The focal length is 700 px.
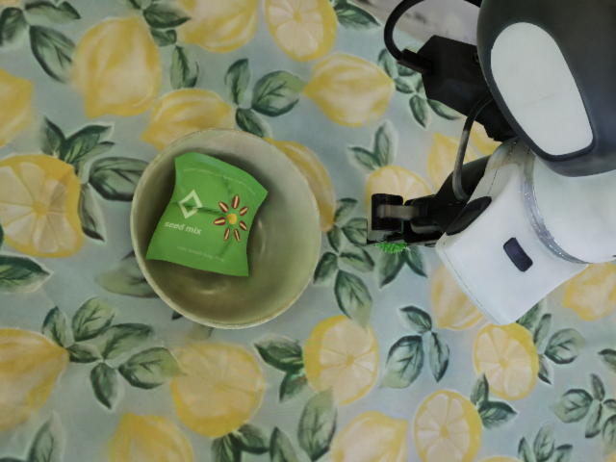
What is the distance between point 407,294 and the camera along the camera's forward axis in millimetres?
637

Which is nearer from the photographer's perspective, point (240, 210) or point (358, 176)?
point (240, 210)

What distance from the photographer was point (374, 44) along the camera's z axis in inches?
26.25

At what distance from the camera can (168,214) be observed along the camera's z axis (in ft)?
1.710

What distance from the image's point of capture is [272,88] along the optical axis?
60.6 centimetres

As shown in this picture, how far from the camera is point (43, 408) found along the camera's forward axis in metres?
0.479

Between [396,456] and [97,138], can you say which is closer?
[97,138]

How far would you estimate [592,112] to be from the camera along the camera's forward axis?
31.6cm

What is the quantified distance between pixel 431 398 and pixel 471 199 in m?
0.269

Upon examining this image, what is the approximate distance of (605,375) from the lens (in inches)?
28.93

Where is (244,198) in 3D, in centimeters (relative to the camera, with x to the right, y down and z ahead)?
(-4.9, -2.5, 54.7)

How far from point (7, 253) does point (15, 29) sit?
0.168 metres

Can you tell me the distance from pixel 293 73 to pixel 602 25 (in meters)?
0.351

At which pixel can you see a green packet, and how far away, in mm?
[205,224], 527 mm

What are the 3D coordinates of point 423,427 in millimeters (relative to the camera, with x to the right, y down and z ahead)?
(103, 176, 625)

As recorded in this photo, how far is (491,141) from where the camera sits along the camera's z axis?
715 mm

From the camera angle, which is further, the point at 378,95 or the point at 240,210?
the point at 378,95

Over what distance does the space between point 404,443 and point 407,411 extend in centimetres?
2.7
